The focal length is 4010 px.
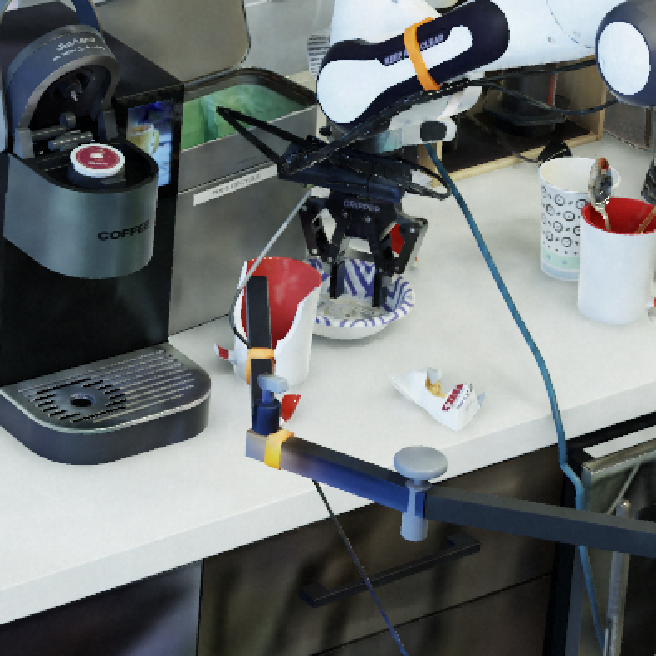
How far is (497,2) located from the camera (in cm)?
382.3

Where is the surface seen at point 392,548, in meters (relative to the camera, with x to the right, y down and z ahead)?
(0.065, 0.220, 4.009)

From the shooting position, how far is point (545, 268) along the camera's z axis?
4.33 m

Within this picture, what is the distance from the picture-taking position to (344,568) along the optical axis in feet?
13.05

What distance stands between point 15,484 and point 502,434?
50.7cm

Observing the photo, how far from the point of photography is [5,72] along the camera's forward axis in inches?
153.83

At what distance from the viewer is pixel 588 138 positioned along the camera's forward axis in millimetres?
4636

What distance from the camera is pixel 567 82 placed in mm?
4663

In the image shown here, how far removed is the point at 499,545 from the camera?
4.11 metres

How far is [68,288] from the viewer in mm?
3939

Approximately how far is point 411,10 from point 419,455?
2.673ft

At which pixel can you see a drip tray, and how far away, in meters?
(108,407), 3.920 meters

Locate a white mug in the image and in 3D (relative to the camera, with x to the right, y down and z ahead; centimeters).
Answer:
(626,279), at (31.4, -5.1, 421.4)

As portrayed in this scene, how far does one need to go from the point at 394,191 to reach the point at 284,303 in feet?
0.57

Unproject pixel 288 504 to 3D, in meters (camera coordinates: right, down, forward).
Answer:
(-0.038, 0.170, 3.879)

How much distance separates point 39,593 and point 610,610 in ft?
2.26
